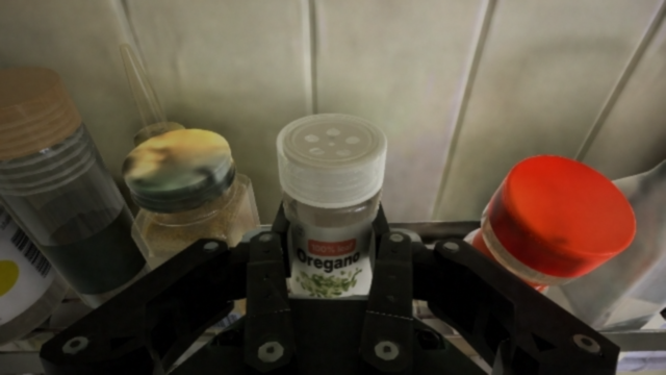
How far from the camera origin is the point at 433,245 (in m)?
0.271

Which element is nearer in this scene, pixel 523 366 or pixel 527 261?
pixel 523 366

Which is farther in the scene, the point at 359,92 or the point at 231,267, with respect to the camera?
the point at 359,92

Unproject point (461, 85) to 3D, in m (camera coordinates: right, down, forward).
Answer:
(0.069, -0.054, 0.187)

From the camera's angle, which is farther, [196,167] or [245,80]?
[245,80]

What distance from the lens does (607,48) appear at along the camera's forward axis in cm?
17.7

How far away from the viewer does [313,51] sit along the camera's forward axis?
6.85 inches

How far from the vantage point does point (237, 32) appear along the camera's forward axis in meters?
0.166

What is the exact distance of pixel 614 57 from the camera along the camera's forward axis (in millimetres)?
180

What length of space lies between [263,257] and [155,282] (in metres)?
0.033

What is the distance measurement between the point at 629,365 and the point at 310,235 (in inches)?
31.13

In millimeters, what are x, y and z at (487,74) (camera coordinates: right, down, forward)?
(81, -59, 183)

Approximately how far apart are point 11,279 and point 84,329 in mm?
152

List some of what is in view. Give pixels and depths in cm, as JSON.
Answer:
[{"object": "container", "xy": [308, 169], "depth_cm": 12.2}]

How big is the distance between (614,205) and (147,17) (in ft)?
0.682

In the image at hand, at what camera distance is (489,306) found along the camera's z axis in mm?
105

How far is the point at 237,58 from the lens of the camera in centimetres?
17.4

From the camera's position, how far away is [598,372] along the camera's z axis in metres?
0.078
